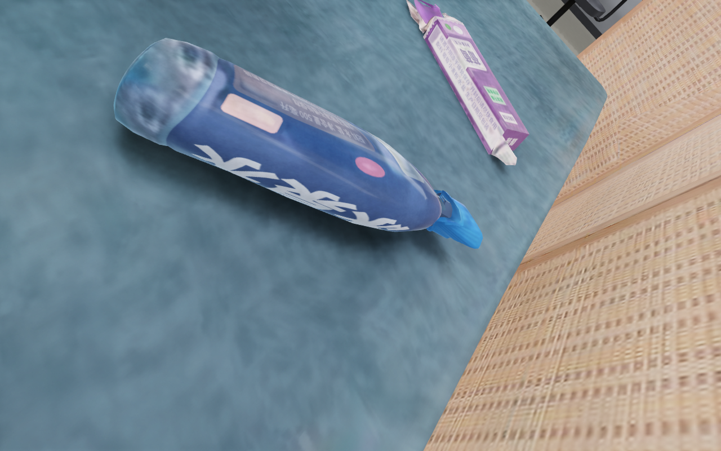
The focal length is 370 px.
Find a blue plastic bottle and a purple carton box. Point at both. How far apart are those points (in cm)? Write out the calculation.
Blue plastic bottle: pixel (236, 105), depth ≈ 20.2 cm
Purple carton box: pixel (453, 36), depth ≈ 49.1 cm
Difference in the image plane ≈ 26.6 cm
Depth difference = 49.1 - 20.2 = 28.9 cm
Straight-line distance = sqrt(difference in the image plane^2 + depth difference^2) = sqrt(26.6^2 + 28.9^2) = 39.3 cm
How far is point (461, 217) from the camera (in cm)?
28.0
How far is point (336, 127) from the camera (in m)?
0.234
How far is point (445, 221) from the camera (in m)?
0.277
